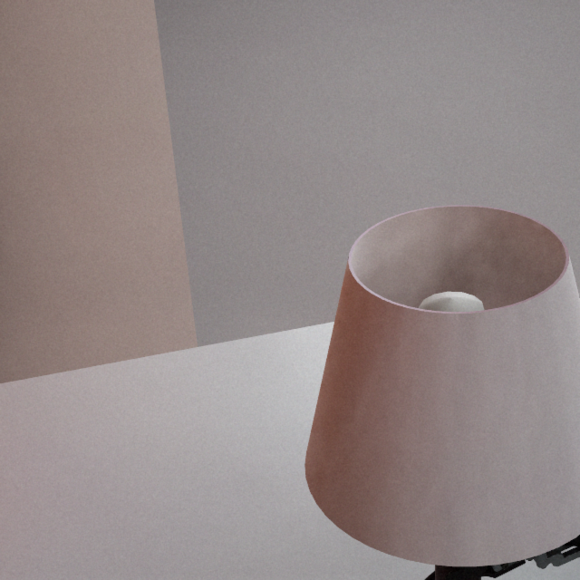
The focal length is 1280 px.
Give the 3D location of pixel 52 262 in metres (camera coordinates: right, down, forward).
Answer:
(-0.400, -0.046, 2.156)

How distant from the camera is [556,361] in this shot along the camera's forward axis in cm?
81.6

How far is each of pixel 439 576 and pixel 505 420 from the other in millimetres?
219

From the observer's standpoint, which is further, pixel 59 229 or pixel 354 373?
pixel 59 229

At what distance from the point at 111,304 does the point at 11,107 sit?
398 mm

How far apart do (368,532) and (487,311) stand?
180 millimetres

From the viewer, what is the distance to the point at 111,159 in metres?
2.096

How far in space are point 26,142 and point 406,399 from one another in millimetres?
1361

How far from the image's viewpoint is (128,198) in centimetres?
213.6

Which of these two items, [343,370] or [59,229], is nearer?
[343,370]

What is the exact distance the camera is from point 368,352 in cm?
82.6

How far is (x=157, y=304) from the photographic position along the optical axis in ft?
7.370

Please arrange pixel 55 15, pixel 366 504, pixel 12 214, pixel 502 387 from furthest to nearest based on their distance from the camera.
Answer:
pixel 12 214 > pixel 55 15 > pixel 366 504 > pixel 502 387

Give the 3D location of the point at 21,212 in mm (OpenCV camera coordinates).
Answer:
(-440, -127, 2099)

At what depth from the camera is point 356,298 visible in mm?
830

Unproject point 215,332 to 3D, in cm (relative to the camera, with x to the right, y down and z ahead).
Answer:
(-17.2, 9.7, 295.0)

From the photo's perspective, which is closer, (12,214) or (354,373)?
(354,373)

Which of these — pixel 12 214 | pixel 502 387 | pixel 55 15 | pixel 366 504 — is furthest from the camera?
pixel 12 214

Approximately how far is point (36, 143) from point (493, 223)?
1280mm

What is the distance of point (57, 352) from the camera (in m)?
2.241

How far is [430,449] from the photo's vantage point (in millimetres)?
818

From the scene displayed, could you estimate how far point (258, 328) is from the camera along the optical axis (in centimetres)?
295.0

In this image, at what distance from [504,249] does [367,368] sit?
0.161m
